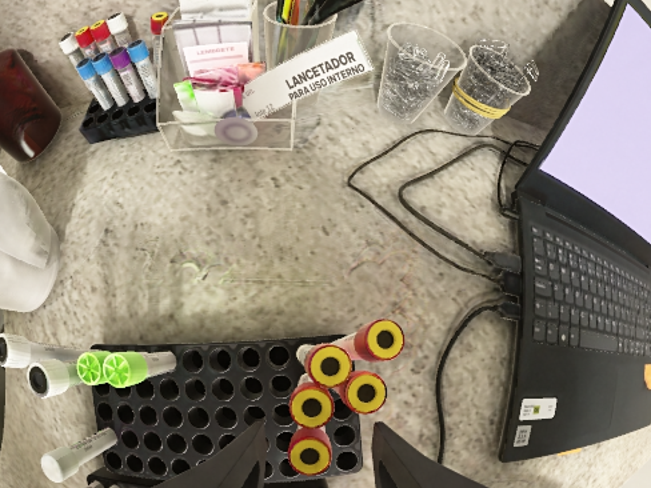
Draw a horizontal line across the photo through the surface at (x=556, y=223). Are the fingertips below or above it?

Below

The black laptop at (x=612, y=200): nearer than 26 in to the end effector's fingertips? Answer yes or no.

Yes

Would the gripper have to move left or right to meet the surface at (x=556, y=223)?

Right

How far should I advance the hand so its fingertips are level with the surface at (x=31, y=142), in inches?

5.0 in

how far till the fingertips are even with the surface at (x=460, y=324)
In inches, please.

4.6 in

